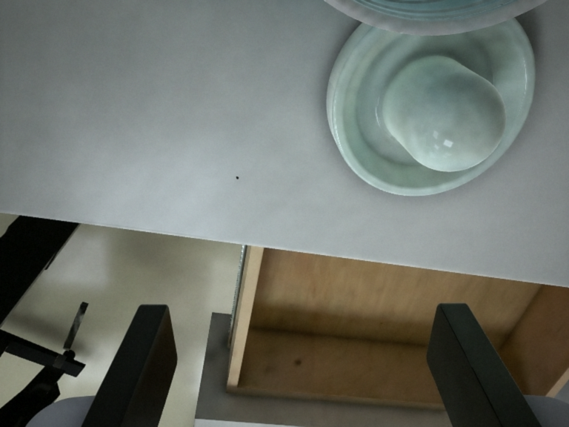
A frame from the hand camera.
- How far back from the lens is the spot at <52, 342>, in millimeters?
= 1518
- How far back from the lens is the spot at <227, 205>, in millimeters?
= 248
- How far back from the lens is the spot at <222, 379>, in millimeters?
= 473
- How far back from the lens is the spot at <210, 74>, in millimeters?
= 208
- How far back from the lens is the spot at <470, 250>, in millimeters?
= 272
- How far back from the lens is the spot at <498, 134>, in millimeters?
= 163
